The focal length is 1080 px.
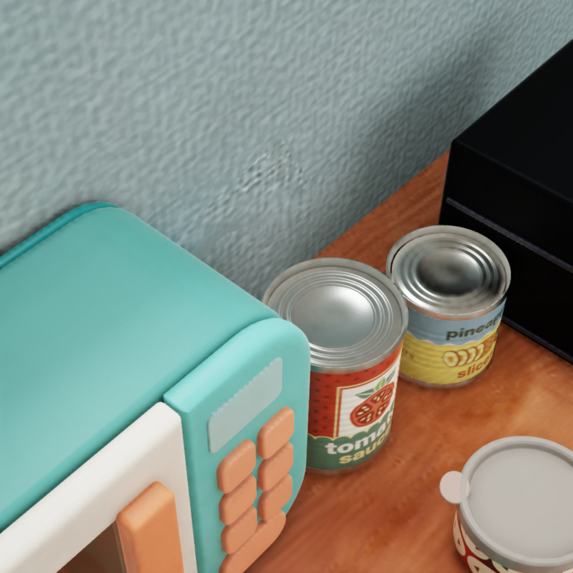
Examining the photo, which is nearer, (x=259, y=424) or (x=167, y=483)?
(x=167, y=483)

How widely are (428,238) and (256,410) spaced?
7.24 inches

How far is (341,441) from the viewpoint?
1.672 ft

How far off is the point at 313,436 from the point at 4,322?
6.70 inches

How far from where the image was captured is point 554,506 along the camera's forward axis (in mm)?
484

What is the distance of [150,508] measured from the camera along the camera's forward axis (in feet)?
1.21

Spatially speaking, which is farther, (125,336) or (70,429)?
(125,336)

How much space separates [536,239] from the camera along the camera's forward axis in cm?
53.8

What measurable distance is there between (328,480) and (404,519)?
41 millimetres

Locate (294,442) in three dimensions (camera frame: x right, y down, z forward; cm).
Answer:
(0.3, 6.7, 46.5)

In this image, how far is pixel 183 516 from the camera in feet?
1.35

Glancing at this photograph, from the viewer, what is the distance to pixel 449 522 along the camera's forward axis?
51.4 cm

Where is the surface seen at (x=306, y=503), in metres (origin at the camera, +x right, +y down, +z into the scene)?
(0.010, 0.105, 0.520)

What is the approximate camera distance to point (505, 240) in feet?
1.82

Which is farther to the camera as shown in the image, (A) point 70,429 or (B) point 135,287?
(B) point 135,287

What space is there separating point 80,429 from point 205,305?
69 mm

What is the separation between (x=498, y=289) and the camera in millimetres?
537

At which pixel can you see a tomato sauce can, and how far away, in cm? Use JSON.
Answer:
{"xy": [348, 420], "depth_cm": 49.8}
